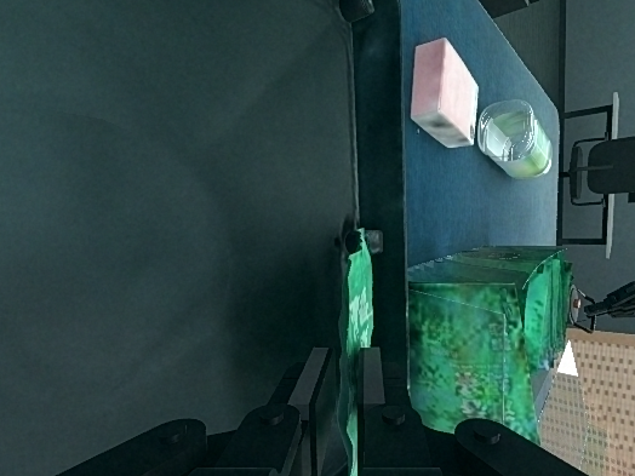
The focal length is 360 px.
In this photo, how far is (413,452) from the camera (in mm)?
60

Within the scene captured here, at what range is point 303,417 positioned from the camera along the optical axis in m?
0.082

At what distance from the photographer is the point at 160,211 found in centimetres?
13.8

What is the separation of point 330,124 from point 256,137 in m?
0.048

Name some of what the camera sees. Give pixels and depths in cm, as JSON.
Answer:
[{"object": "clear bottle", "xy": [521, 156], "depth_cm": 36.2}, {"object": "green tea sachet", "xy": [360, 281], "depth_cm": 12.7}]

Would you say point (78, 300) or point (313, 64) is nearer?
point (78, 300)

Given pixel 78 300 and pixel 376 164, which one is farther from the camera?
pixel 376 164

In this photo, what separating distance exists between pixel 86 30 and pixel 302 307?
0.128m

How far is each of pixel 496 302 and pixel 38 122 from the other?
0.651 feet

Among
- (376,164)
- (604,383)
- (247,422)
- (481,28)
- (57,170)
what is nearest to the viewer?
(247,422)

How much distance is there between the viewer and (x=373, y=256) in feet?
0.678

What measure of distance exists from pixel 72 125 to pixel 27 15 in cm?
2.8

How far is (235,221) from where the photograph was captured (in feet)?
0.522

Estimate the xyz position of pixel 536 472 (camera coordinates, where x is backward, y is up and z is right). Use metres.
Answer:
(-0.052, -0.040, 0.037)

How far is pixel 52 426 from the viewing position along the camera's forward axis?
11.5 centimetres

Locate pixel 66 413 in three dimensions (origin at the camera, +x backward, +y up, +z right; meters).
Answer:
(-0.117, -0.054, -0.074)

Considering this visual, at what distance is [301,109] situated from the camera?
0.182 metres

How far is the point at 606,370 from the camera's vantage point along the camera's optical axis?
2.623ft
